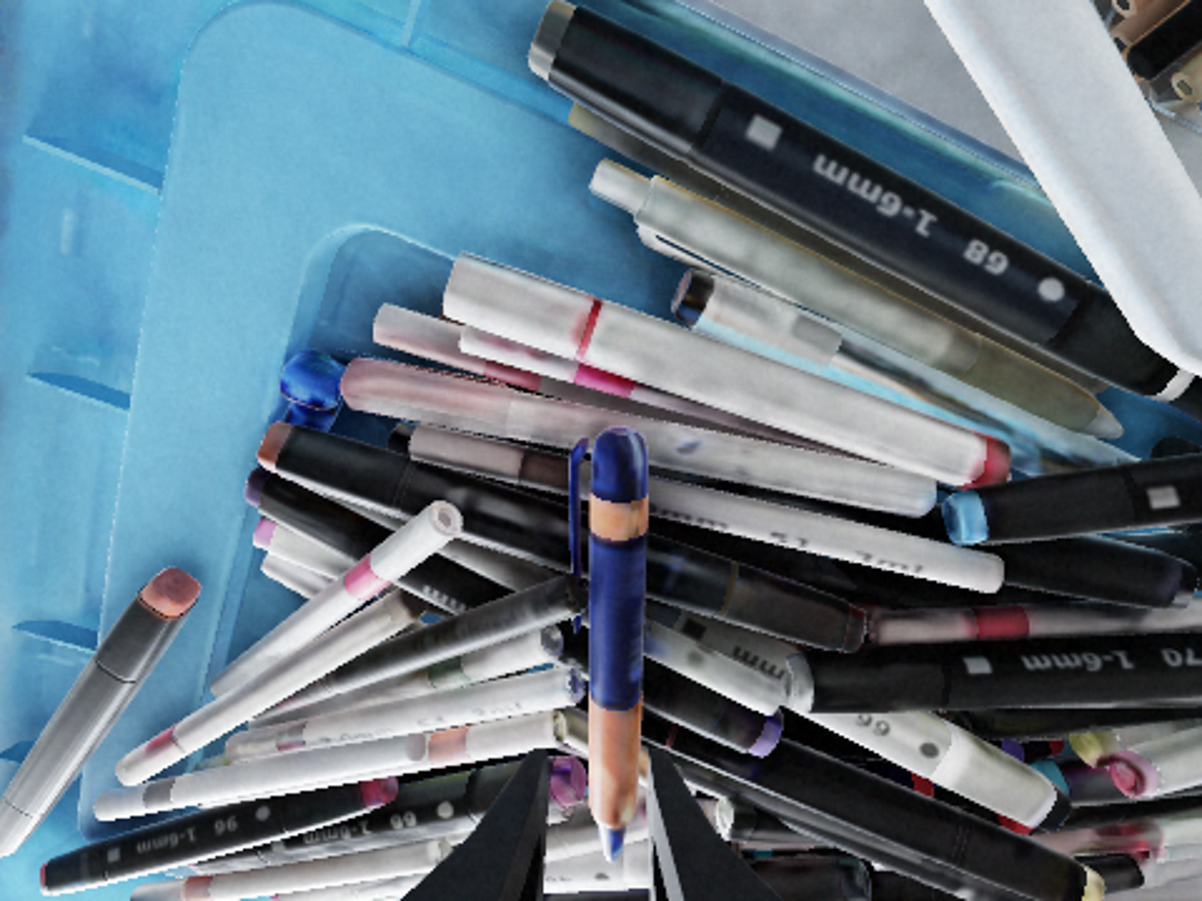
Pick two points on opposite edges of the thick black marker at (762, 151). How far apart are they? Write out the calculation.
Physical size ≈ 12.1 cm
Opposite edges: (537, 30), (1076, 320)
Size in pixels = sqrt((1076 - 537)^2 + (320 - 30)^2) = 612 px
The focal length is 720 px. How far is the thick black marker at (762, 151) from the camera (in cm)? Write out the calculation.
Distance = focal length * physical size / size in pixels = 720 * 12.1 / 612 = 14.2 cm
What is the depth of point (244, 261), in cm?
16.2
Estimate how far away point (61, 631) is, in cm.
22.4
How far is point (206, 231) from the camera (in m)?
0.159
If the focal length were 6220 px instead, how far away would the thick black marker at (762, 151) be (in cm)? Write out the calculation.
Distance = focal length * physical size / size in pixels = 6220 * 12.1 / 612 = 123.0 cm
